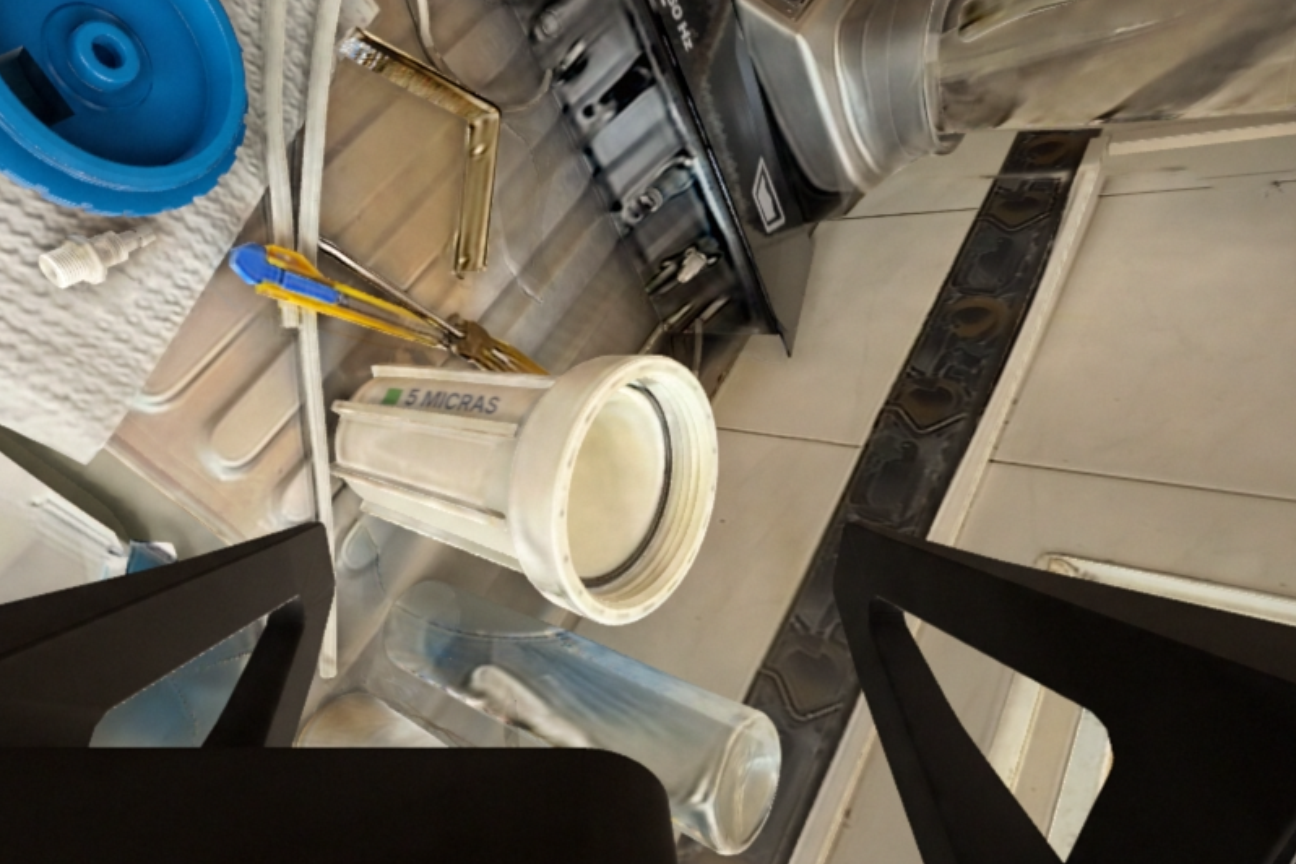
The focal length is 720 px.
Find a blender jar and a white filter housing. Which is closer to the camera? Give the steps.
Blender jar: at (1028, 43), depth: about 43.3 cm
White filter housing: at (588, 460), depth: about 37.0 cm
Compare the depths: 37.0 < 43.3
Answer: white filter housing
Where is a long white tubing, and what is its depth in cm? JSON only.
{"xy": [275, 65], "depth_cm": 33.0}
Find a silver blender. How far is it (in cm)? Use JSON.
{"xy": [843, 135], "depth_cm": 52.0}
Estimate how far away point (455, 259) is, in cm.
42.8
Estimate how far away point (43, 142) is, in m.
0.239
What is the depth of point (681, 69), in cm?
40.1
